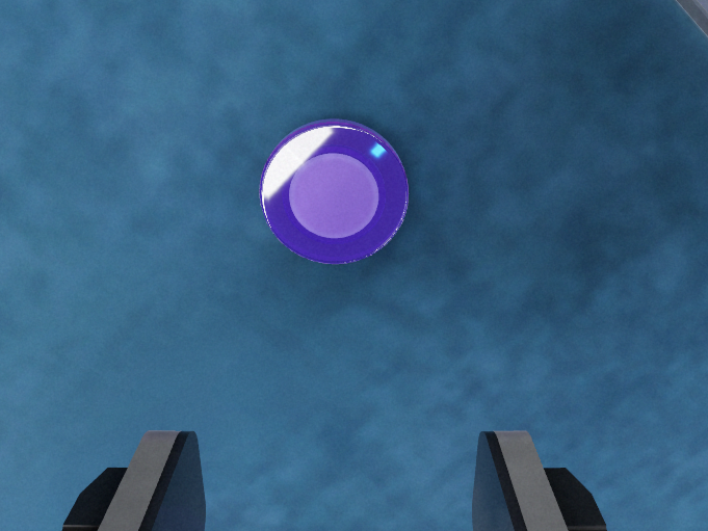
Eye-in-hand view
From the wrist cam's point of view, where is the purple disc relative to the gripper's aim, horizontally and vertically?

Shift 4 mm left and 39 mm up.

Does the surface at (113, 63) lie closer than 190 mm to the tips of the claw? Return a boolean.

True

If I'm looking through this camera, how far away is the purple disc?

The camera is 122 mm from the purple disc.

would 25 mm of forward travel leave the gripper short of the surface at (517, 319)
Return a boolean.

True

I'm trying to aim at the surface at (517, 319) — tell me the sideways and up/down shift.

Roughly 40 mm right and 1 mm up.

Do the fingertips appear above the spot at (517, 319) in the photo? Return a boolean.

False.

